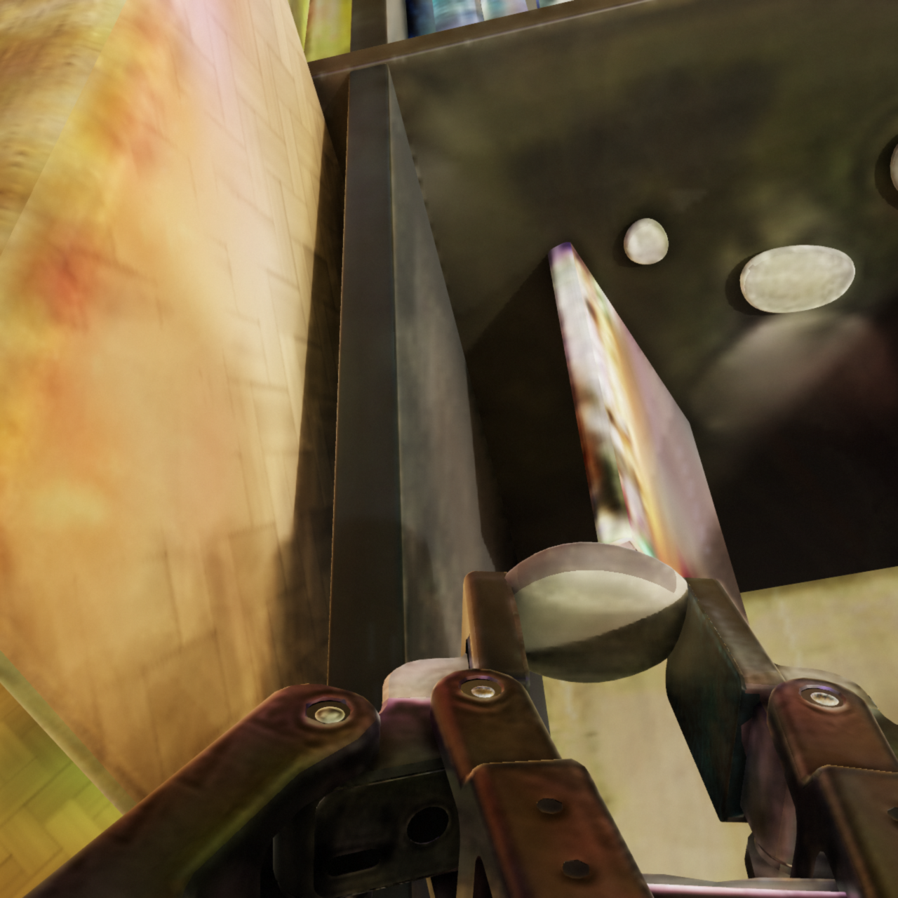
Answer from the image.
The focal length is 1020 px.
How far left or right, up or down, and forward or back must the fingertips move to reach the long white pebble at pixel (792, 275)?
[A] 142 millimeters left, 23 millimeters down and 311 millimeters forward
[B] 142 millimeters left, 23 millimeters up and 311 millimeters forward
[C] 142 millimeters right, 23 millimeters down and 311 millimeters forward
[D] 142 millimeters right, 23 millimeters up and 311 millimeters forward
D
How far left or right, up or down, and forward or back must the fingertips move to reach the small white pebble at pixel (648, 233)?
[A] 73 millimeters right, 42 millimeters up and 302 millimeters forward
[B] 73 millimeters left, 42 millimeters up and 302 millimeters forward
[C] 73 millimeters left, 42 millimeters down and 302 millimeters forward
[D] 73 millimeters right, 42 millimeters down and 302 millimeters forward
A
Does the paperback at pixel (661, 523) sit on the left-hand side of the gripper in this picture?
[A] No
[B] Yes
A
Distance from the jaw tips to the paperback along the approach axis?
[A] 315 millimeters
[B] 494 millimeters
[C] 201 millimeters
C
